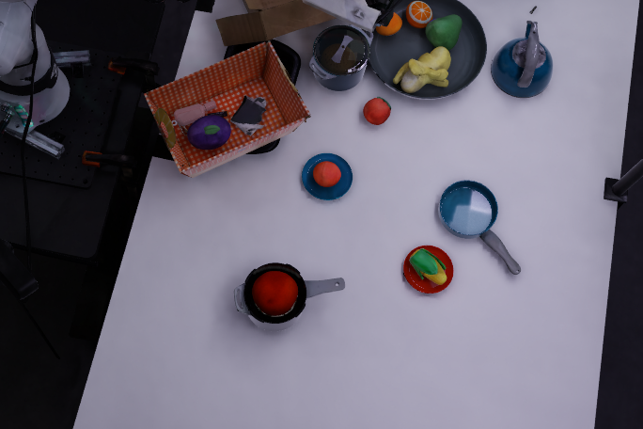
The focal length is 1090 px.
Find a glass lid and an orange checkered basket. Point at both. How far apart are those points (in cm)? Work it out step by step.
Glass lid: pixel (352, 55), depth: about 214.7 cm
Orange checkered basket: pixel (272, 81), depth: about 213.7 cm
Gap across the image: about 16.8 cm
Depth gap = 214.7 - 213.7 = 1.0 cm
Straight-line distance = sqrt(gap across the image^2 + depth gap^2) = sqrt(16.8^2 + 1.0^2) = 16.8 cm
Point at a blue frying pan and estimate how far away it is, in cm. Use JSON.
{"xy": [462, 215], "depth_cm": 211.3}
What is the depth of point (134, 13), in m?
2.32
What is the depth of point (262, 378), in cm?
198.6
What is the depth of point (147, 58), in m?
2.28
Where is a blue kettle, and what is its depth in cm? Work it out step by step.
Position in the image: (521, 87)
Edges: (501, 90), (545, 45)
Apparent size = sqrt((545 - 501)^2 + (90 - 45)^2) = 63 px
Real size: about 12.3 cm
Depth = focal length * real size / apparent size = 1090 * 12.3 / 63 = 212.8 cm
